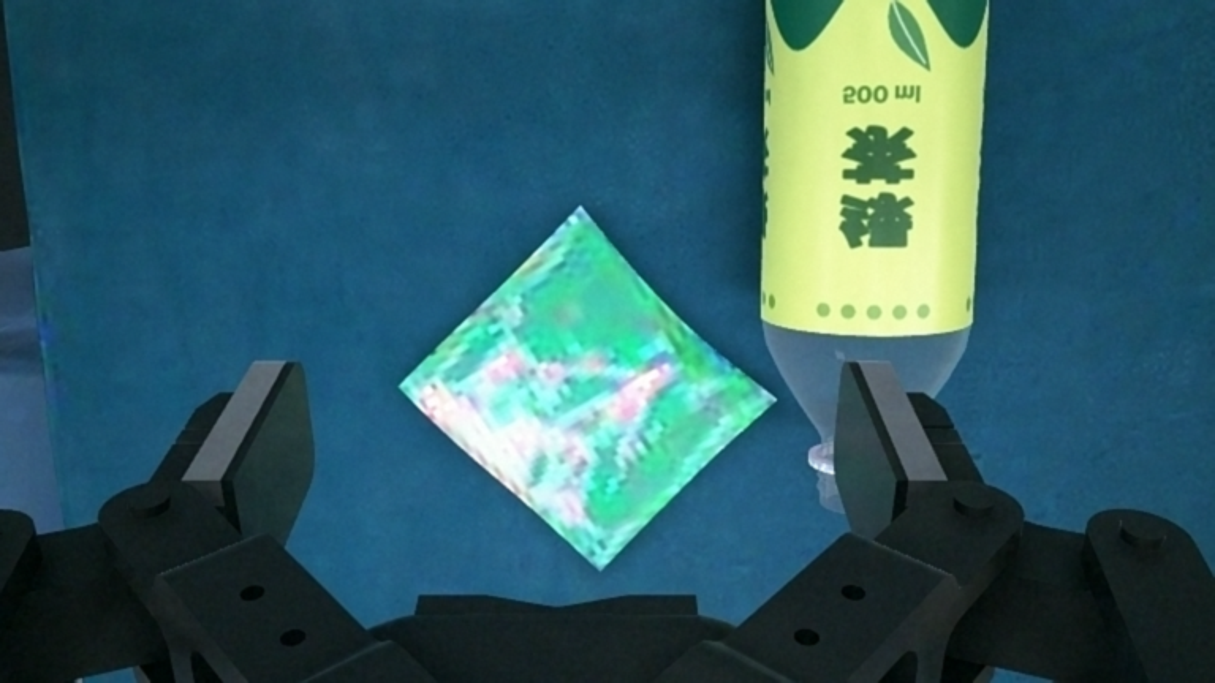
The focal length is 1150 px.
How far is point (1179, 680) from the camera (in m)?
0.114
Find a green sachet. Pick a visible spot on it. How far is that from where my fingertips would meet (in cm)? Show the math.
Where the fingertips would meet: pixel (573, 394), depth ≈ 19.2 cm
Green sachet: pixel (513, 381), depth ≈ 41.0 cm
Forward = object depth − fingertip depth = 41.0 − 19.2 = 21.8 cm
Right of the fingertips ≈ -2.8 cm
Down from the fingertips ≈ 0.5 cm
Straight-line distance = √(forward² + right² + down²) = √(21.8² + (-2.8)² + 0.5²) = 22.0 cm
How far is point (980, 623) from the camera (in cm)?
14.1
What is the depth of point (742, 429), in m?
0.413
